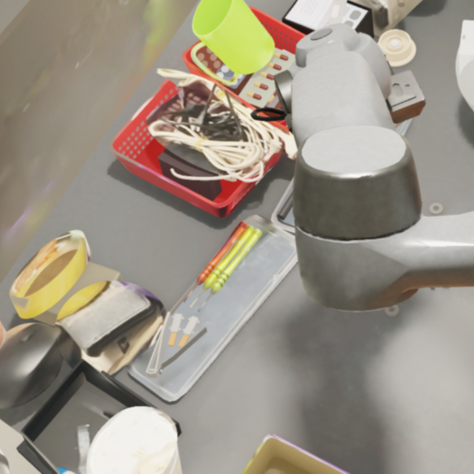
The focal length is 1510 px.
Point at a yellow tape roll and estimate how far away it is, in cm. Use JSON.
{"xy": [61, 265], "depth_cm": 175.0}
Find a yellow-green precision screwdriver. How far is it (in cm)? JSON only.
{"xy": [247, 235], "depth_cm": 177.6}
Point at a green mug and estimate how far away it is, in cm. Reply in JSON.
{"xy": [229, 43], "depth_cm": 183.3}
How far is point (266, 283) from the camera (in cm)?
174.6
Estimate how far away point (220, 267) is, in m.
1.755
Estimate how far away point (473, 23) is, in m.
1.745
